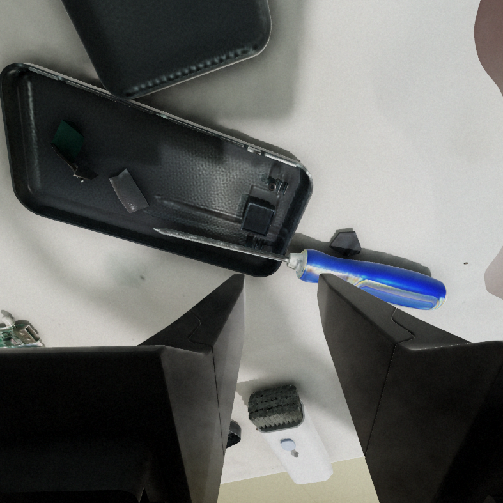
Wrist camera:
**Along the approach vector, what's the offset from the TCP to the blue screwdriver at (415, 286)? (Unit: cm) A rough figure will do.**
around 5 centimeters

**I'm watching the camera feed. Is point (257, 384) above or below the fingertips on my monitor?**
below

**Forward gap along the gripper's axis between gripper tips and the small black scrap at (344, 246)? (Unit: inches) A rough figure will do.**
around 3 inches

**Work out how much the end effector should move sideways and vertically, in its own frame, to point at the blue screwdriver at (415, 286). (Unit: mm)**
81 millimeters to the right and 30 millimeters down

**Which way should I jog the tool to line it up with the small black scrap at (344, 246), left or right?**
right

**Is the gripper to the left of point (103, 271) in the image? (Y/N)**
N

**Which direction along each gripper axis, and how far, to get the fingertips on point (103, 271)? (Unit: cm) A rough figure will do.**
11 centimeters to the left, 3 centimeters down and 8 centimeters forward

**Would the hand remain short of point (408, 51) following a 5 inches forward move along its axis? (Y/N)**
N

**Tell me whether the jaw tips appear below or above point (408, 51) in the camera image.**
below

